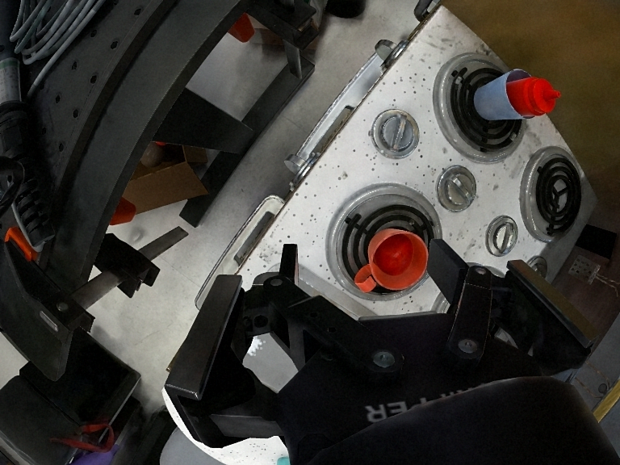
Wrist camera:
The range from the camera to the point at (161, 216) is 86.4 cm.
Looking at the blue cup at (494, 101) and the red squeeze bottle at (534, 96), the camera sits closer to the red squeeze bottle.
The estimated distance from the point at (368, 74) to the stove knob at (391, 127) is 17.5 cm.
